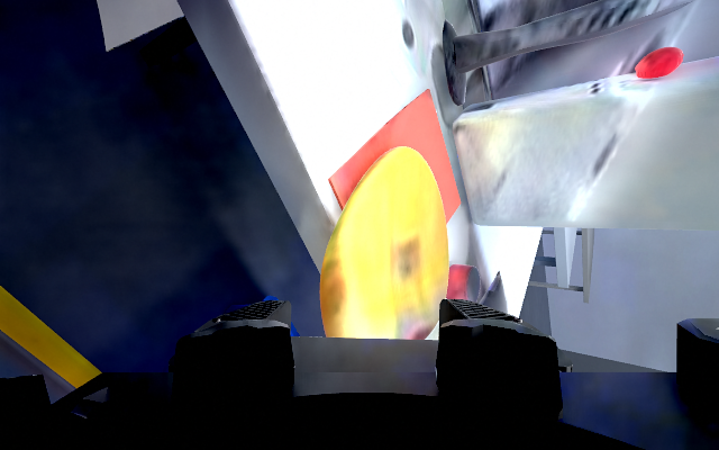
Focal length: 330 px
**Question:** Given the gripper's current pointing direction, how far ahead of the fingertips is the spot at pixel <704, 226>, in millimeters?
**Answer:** 135 mm

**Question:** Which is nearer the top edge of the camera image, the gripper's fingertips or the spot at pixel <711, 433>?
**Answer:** The gripper's fingertips

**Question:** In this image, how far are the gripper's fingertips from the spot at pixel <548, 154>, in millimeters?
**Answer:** 290 mm

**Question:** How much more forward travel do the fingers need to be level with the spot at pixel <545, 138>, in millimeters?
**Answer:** 164 mm

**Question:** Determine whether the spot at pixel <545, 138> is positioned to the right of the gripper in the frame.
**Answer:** Yes

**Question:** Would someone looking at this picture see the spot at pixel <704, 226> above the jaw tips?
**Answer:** Yes

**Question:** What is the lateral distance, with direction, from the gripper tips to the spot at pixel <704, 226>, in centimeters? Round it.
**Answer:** Right by 34 cm

